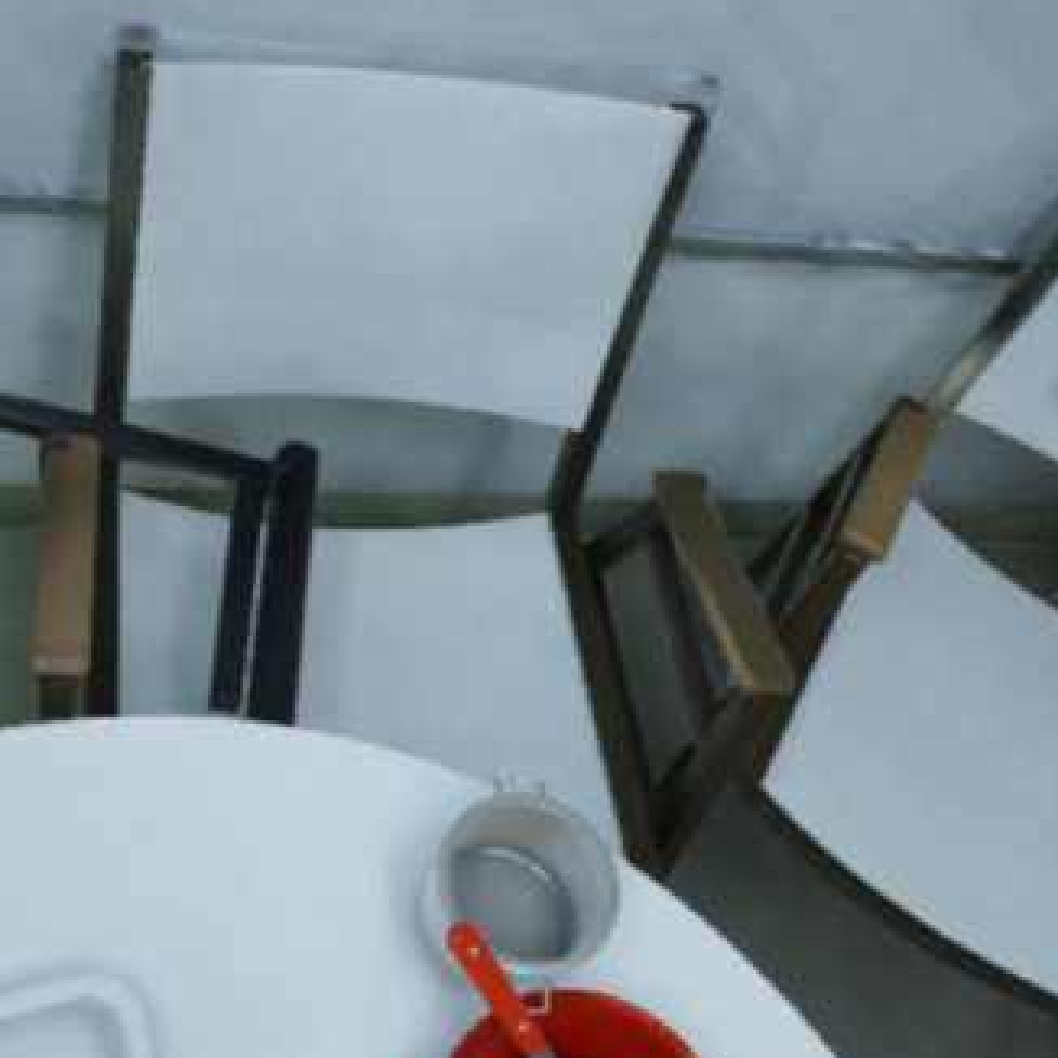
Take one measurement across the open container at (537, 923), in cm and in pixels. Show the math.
Physical size ≈ 9.8 cm
Edge pixels: (445, 839), (592, 956)
Size in pixels = √((592 - 445)² + (956 - 839)²) = 188 px
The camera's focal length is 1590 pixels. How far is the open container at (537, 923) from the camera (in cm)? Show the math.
Depth = focal length · physical size / size in pixels = 1590 · 9.8 / 188 = 82.9 cm
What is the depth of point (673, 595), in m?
1.304
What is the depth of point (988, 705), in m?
1.492
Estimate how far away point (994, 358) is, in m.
1.470
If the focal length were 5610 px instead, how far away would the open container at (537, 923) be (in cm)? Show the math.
Depth = focal length · physical size / size in pixels = 5610 · 9.8 / 188 = 292.4 cm
